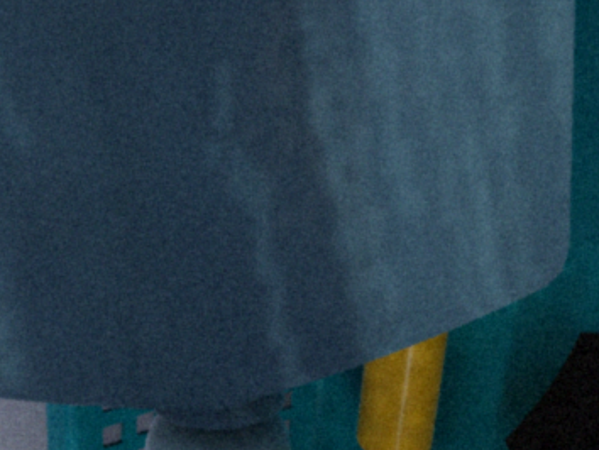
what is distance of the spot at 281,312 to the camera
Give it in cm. around 7.5 cm
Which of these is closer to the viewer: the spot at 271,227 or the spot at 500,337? the spot at 271,227
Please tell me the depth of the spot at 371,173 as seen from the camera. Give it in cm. around 7.4 cm
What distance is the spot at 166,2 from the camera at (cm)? around 6.8 cm
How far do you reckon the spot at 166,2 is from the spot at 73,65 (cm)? around 1.1 cm
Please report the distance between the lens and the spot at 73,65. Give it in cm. around 6.9 cm
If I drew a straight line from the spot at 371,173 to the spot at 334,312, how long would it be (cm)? around 1.4 cm
